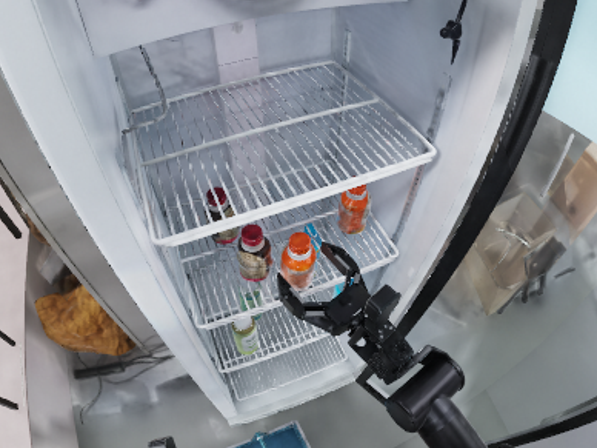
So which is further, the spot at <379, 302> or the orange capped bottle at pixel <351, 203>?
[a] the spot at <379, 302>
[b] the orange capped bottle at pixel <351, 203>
[b] the orange capped bottle at pixel <351, 203>
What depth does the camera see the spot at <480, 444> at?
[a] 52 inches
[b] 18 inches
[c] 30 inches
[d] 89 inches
[b] 18 inches
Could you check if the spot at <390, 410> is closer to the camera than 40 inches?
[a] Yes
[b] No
[a] Yes
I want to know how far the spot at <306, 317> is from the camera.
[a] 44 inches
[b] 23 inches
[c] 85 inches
[b] 23 inches
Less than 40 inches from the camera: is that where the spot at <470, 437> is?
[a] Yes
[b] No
[a] Yes
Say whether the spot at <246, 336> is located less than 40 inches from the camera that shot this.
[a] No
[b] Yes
[b] Yes
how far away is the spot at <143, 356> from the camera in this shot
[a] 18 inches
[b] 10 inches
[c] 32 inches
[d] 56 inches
[d] 56 inches
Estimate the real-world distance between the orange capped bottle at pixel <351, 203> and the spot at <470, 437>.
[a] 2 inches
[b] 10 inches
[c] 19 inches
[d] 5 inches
[c] 19 inches
